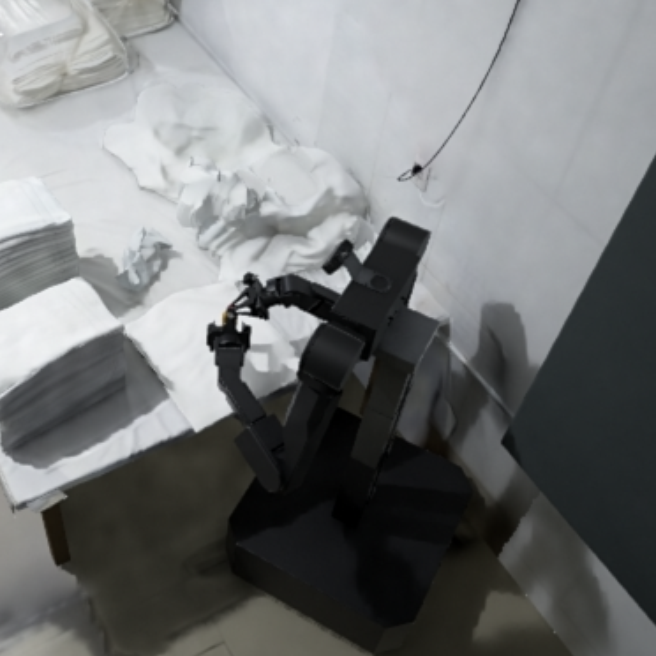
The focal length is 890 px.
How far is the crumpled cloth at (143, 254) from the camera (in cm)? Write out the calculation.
True span ≈ 19.3 cm
Edge pixels: (127, 287), (156, 231)
Span in the image = √((156 − 127)² + (287 − 231)²) = 63 px
Depth = focal length × true span / span in the image = 890 × 19.3 / 63 = 272.7 cm
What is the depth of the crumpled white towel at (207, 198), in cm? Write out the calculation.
True span ≈ 22.0 cm
Edge pixels: (178, 182), (241, 218)
Span in the image = √((241 − 178)² + (218 − 182)²) = 73 px
Depth = focal length × true span / span in the image = 890 × 22.0 / 73 = 268.2 cm
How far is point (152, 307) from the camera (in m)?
2.625
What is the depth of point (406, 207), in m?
2.667
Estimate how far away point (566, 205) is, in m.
2.078
